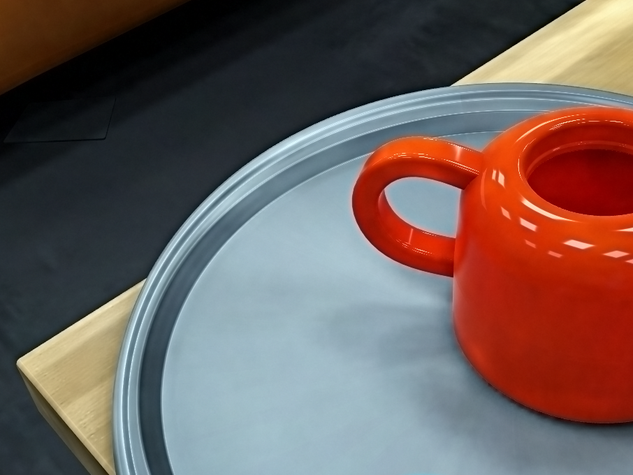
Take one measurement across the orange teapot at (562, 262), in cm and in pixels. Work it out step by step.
True size ≈ 11.5 cm
Opposite edges: (536, 115), (591, 422)
Size in the image = sqrt((591 - 536)^2 + (422 - 115)^2) = 312 px
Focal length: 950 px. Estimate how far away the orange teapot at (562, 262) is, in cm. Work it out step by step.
Depth = focal length * true size / size in the image = 950 * 11.5 / 312 = 35.0 cm
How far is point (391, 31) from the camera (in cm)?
205.0
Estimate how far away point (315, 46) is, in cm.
204.4
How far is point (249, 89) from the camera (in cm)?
194.5
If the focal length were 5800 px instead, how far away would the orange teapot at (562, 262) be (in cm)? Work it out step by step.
Depth = focal length * true size / size in the image = 5800 * 11.5 / 312 = 213.8 cm
